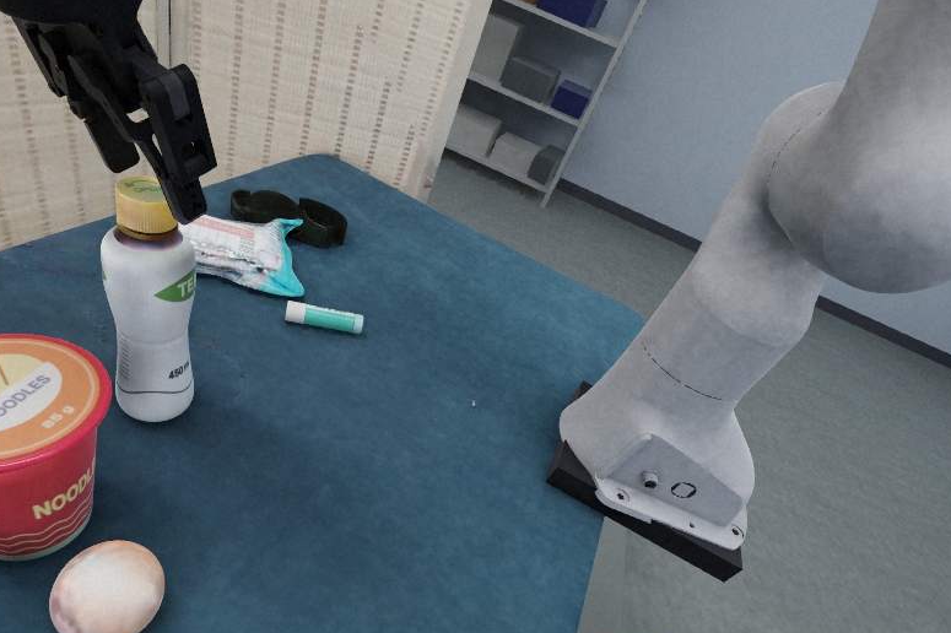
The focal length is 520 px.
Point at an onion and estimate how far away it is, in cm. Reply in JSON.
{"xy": [128, 594], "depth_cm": 31.2}
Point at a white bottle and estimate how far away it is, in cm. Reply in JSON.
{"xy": [144, 319], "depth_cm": 39.0}
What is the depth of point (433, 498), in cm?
50.3
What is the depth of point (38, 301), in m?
0.54
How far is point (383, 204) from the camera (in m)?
0.94
